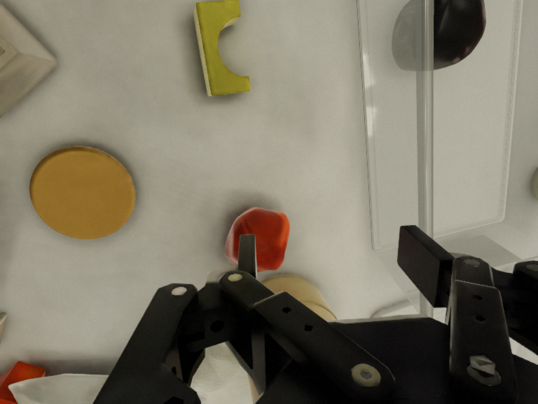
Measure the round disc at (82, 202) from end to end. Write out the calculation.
Actual span: about 7.4 cm
Edge pixels: (82, 145), (82, 239)
Span in pixels = 239 - 145 = 94 px
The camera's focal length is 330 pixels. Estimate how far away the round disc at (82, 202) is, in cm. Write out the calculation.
Distance = focal length * actual span / span in pixels = 330 * 7.4 / 94 = 26.0 cm
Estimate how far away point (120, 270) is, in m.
0.297
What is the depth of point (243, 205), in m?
0.303
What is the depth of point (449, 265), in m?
0.126
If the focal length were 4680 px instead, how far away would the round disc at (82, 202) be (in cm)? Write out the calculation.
Distance = focal length * actual span / span in pixels = 4680 * 7.4 / 94 = 368.4 cm
